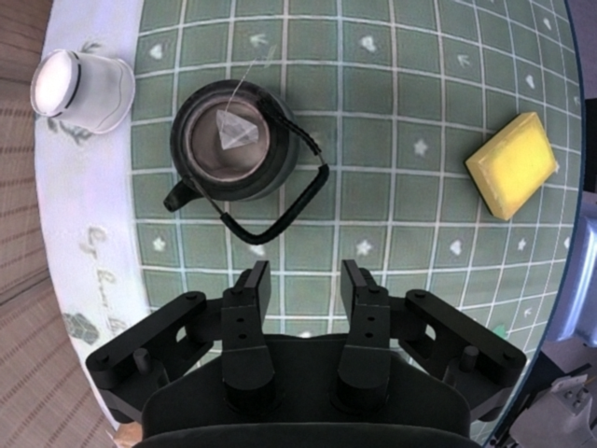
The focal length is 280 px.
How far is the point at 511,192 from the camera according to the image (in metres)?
0.215

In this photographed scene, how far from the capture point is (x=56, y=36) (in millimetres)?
197

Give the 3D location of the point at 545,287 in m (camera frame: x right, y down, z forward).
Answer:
(0.329, 0.084, 0.272)

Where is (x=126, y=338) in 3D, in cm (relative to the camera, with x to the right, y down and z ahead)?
(-5.7, 3.8, 7.7)

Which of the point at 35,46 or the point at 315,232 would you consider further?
the point at 35,46

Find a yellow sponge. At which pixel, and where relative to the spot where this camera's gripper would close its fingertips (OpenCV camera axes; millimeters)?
(506,156), offset (188, -93, 53)

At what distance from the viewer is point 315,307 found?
26.9 centimetres

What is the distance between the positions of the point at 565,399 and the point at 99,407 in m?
1.030

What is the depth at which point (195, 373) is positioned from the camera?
6.6 centimetres

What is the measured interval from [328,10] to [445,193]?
20.2cm

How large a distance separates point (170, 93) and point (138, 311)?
230 mm

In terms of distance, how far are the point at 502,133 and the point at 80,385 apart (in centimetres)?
92.8

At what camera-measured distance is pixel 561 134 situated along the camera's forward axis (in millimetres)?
227

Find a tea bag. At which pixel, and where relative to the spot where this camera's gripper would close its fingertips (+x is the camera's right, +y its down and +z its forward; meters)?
(245, 129), offset (-0.040, -0.096, 0.032)

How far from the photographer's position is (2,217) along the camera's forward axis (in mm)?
325

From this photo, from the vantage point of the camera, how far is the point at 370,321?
0.082 m

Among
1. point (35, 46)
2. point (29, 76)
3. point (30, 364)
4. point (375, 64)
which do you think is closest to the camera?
point (375, 64)

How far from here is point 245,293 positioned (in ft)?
0.371

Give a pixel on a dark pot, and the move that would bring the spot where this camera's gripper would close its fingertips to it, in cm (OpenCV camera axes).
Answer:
(225, 176), offset (-5.5, -6.4, 3.8)

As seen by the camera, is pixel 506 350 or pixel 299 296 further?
pixel 299 296

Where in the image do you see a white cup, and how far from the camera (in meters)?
(102, 99), 0.184 meters
